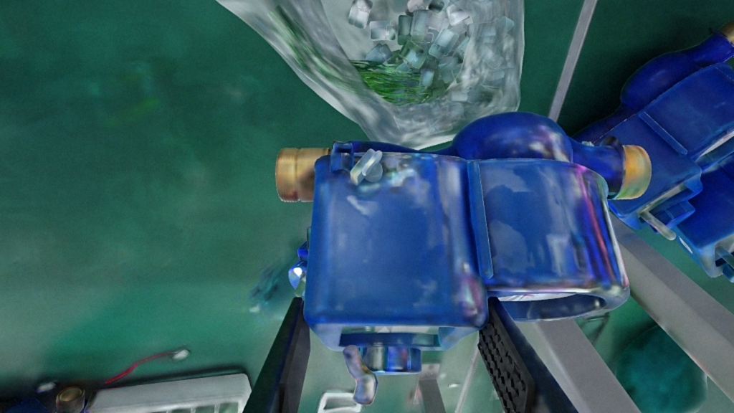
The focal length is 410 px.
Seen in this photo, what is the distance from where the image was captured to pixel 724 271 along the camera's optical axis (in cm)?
44.0

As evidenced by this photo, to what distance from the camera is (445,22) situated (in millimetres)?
354

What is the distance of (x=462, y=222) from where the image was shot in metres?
0.166

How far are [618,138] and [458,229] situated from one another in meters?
0.287

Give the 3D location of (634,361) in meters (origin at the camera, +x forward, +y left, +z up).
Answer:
(0.627, -0.413, -0.239)

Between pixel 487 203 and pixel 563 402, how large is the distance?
8.1 centimetres

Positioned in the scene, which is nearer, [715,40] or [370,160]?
[370,160]

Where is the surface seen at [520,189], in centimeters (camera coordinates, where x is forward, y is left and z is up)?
(17.3, -6.6, 0.7)

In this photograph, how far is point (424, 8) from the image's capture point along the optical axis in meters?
0.349

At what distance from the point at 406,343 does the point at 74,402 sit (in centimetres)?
54.4

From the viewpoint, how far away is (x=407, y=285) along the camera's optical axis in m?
0.150

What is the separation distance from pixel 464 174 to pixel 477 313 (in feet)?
0.194

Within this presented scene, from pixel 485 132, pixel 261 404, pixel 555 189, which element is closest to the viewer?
pixel 261 404

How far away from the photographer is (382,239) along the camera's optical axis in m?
0.158

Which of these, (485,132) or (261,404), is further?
(485,132)

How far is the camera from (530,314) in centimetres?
22.2

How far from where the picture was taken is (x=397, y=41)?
0.359 meters
